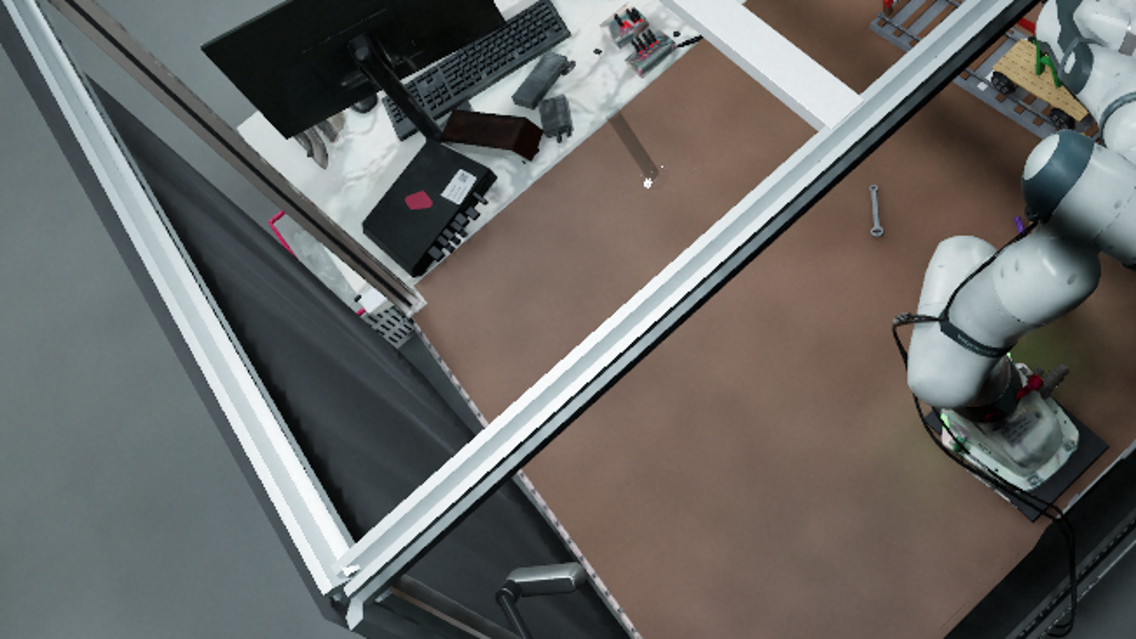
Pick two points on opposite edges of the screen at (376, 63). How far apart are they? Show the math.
Physical size: about 54.5 cm
Edges: (269, 121), (494, 1)
Size in pixels = sqrt((494 - 269)^2 + (121 - 1)^2) = 255 px
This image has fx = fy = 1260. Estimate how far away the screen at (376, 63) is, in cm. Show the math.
Distance = focal length * physical size / size in pixels = 1260 * 54.5 / 255 = 269.3 cm
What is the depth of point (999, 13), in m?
0.992
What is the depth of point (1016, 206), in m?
2.245
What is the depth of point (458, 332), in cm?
248.7
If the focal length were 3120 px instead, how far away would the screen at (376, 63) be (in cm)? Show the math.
Distance = focal length * physical size / size in pixels = 3120 * 54.5 / 255 = 666.8 cm
